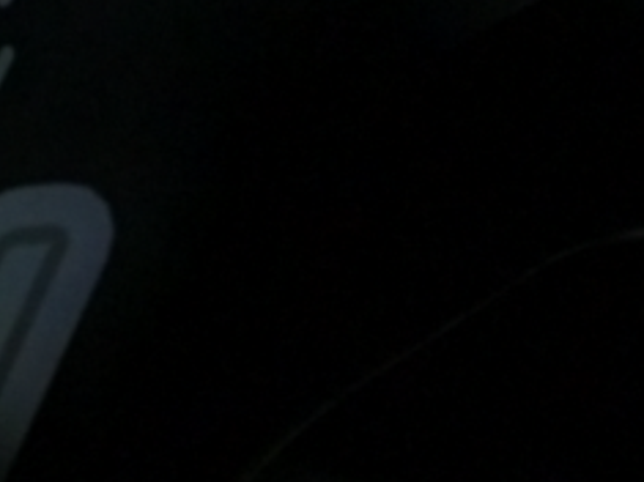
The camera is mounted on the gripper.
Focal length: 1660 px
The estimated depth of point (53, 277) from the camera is 11 centimeters.
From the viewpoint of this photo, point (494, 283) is 10 centimeters away.
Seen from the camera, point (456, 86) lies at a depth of 10 centimeters.
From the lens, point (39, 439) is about 11 centimeters away.
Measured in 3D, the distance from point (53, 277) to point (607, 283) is 4 centimeters.
